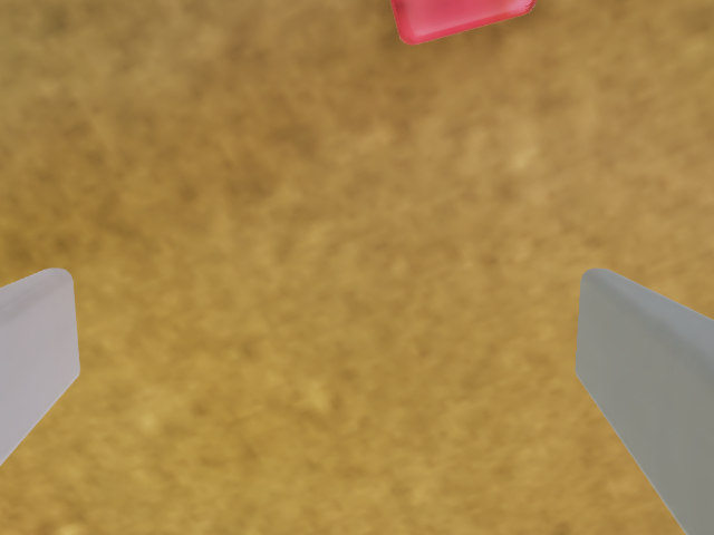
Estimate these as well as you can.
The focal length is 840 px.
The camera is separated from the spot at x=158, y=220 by 0.257 metres.
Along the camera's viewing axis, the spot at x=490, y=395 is 0.285 metres out.
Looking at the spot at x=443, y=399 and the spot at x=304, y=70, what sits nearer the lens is the spot at x=304, y=70.
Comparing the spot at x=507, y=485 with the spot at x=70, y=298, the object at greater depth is the spot at x=507, y=485.
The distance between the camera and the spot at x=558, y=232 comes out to 0.258 metres.
